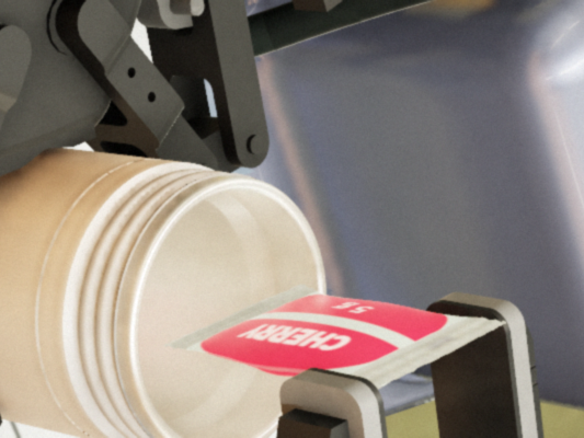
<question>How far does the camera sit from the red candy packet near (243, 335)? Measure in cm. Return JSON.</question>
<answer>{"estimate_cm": 51.9}</answer>
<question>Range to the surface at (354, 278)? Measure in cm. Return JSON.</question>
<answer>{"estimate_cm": 115.3}</answer>
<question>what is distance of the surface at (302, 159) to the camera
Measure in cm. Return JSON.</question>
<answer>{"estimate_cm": 112.7}</answer>
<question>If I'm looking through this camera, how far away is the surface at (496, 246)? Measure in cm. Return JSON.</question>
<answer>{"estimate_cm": 107.6}</answer>
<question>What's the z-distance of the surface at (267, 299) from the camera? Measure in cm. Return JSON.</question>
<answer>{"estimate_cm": 54.5}</answer>
